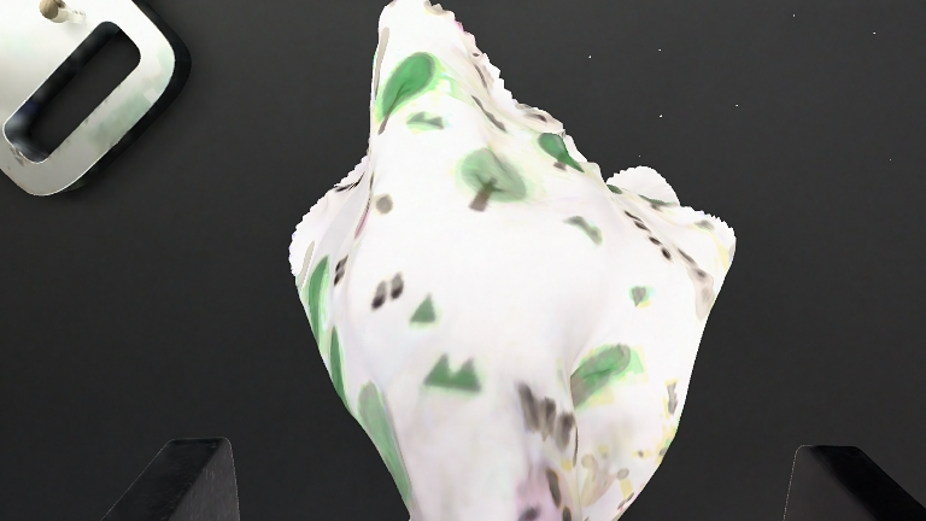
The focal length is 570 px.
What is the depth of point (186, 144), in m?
0.35
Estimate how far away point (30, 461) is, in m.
0.41
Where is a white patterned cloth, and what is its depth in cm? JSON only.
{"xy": [585, 306], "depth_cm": 8.8}
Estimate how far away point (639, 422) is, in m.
0.12
